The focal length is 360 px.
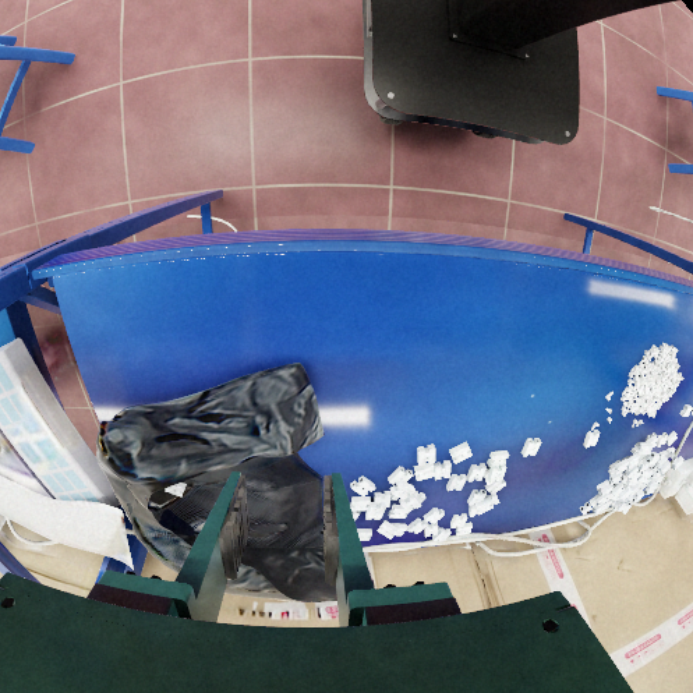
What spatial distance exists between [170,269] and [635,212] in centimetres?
161.1

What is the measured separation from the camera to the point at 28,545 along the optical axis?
350 mm

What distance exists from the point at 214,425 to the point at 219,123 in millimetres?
948

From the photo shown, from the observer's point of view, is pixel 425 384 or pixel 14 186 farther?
pixel 14 186

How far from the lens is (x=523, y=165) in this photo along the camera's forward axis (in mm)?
991

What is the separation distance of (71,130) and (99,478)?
1.121 m

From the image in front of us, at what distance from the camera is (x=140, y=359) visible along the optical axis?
0.905ft

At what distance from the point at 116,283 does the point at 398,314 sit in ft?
0.735

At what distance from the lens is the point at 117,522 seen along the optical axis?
12.28 inches

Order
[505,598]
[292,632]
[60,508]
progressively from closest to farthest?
[292,632]
[60,508]
[505,598]

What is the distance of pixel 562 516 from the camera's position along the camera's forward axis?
46.6 centimetres

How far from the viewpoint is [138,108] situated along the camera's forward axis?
2.597 feet

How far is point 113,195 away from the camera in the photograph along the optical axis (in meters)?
0.904

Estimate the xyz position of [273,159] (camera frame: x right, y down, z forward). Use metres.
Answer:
(-0.194, -0.538, 0.934)

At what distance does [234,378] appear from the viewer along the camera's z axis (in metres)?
0.294

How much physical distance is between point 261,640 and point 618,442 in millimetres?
529

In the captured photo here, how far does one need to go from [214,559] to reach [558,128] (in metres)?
0.894

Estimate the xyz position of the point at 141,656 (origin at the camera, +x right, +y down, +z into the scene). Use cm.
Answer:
(-3.9, 6.1, 4.5)

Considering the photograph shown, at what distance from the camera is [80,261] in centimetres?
23.3

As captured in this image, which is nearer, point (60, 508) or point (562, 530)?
point (60, 508)

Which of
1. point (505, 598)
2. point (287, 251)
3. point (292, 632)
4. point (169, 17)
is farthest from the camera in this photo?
point (169, 17)

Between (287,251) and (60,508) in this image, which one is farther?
(60,508)

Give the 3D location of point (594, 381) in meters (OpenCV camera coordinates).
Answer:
(0.276, 0.032, 0.338)
